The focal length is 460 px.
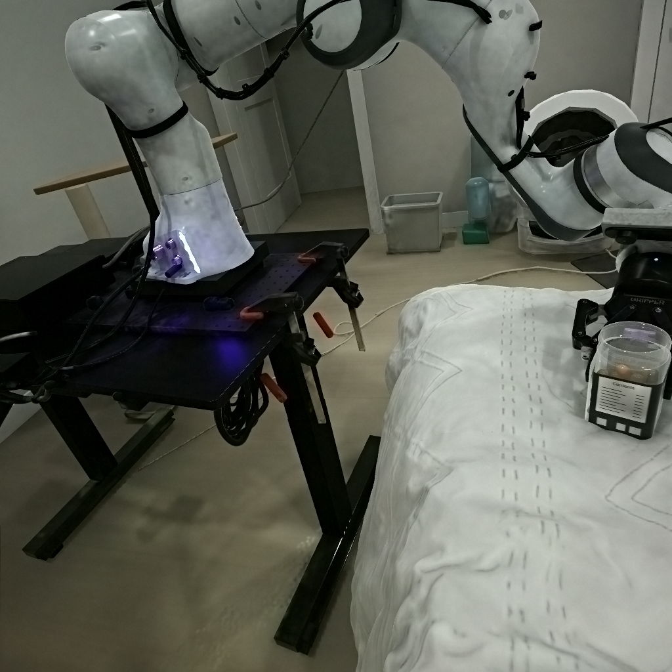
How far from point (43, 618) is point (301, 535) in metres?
0.695

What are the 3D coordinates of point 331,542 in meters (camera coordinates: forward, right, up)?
(1.167, -0.012, -0.518)

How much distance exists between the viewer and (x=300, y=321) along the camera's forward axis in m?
0.897

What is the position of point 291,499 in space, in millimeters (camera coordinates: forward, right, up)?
(1387, -132, -487)

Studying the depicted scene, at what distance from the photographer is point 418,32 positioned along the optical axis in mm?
552

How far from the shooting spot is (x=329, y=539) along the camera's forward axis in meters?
1.174

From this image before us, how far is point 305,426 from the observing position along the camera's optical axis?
97.4cm

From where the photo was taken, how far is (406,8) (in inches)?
21.01

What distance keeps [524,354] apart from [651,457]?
0.654 ft

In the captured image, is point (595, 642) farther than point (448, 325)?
No

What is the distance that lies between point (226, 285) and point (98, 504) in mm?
1124

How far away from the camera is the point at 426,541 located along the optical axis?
1.492 feet

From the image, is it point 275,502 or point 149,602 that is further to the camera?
point 275,502

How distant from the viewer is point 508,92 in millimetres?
564

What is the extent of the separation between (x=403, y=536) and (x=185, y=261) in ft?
1.862

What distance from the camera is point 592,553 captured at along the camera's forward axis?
15.27 inches

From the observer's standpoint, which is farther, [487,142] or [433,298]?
[433,298]

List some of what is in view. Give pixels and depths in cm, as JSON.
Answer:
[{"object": "jar", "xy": [619, 371], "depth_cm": 47.0}]
